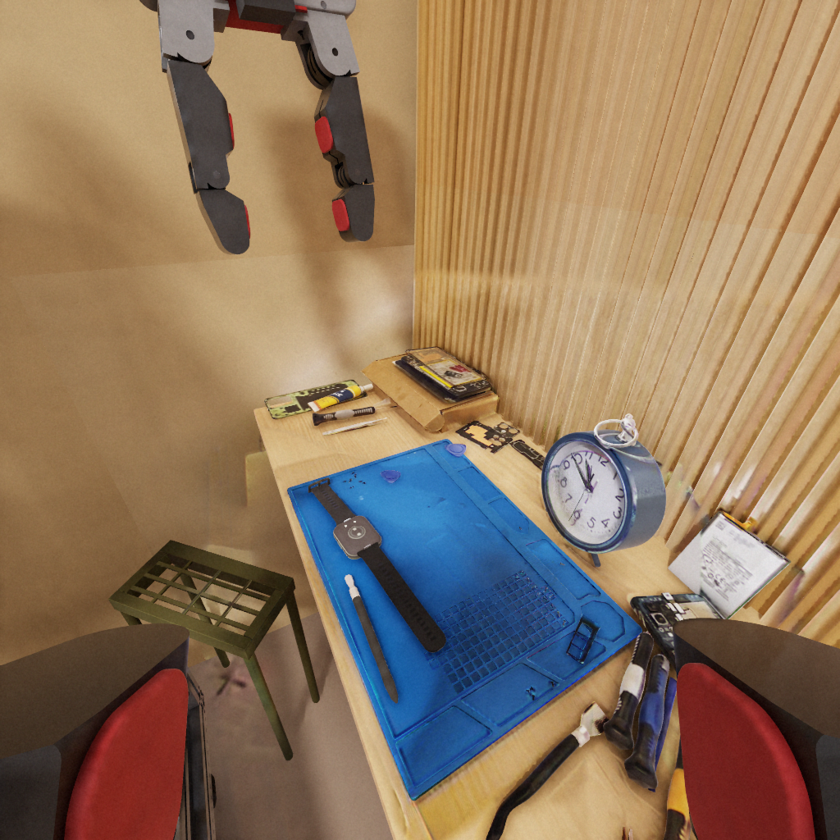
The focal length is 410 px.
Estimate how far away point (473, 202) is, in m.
0.581
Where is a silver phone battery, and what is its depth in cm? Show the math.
Pixel: (724, 570)
Edge pixels: (701, 595), (755, 535)
Apparent span = sqrt((755 - 701)^2 + (595 - 535)^2) = 81 px
True span ≈ 7.5 cm
Distance from the camera = focal length * true span / apparent span = 410 * 7.5 / 81 = 38.0 cm
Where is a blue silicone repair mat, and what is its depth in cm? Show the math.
Pixel: (435, 525)
Edge pixels: (346, 469), (528, 716)
Apparent span = sqrt((528 - 346)^2 + (716 - 469)^2) = 307 px
True span ≈ 31.3 cm
Distance from the camera = focal length * true span / apparent span = 410 * 31.3 / 307 = 41.8 cm
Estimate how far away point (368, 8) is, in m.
0.565
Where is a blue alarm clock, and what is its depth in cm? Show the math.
Pixel: (624, 508)
Edge pixels: (573, 432), (632, 547)
Apparent span = sqrt((632 - 573)^2 + (547 - 432)^2) = 129 px
True span ≈ 11.5 cm
Distance from the camera = focal length * true span / apparent span = 410 * 11.5 / 129 = 36.6 cm
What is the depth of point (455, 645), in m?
0.338
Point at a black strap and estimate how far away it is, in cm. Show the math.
Pixel: (389, 578)
Edge pixels: (365, 546), (440, 649)
Apparent span = sqrt((440 - 365)^2 + (649 - 546)^2) = 127 px
True span ≈ 11.9 cm
Distance from the camera = focal length * true span / apparent span = 410 * 11.9 / 127 = 38.4 cm
